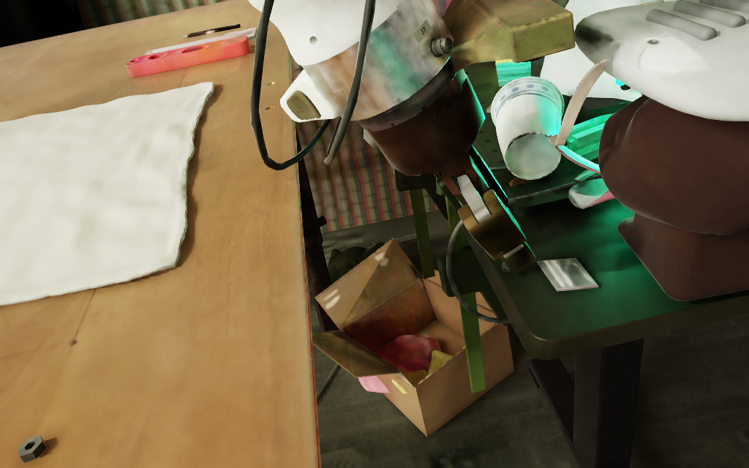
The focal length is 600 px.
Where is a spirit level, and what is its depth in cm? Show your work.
Location: (210, 51)
Edges: (127, 69), (250, 44)
Size in pixels = sqrt((250 - 127)^2 + (69 - 44)^2) = 126 px
Real size ≈ 17.1 cm
Distance = focal length * real size / size in pixels = 600 * 17.1 / 126 = 81.4 cm
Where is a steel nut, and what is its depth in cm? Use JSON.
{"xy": [30, 453], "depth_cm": 28.8}
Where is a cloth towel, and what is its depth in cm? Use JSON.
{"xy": [81, 170], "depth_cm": 57.4}
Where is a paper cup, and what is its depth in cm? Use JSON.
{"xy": [515, 112], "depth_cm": 54.9}
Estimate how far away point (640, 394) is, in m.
1.27
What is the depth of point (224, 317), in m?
0.36
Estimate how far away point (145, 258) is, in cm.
41.9
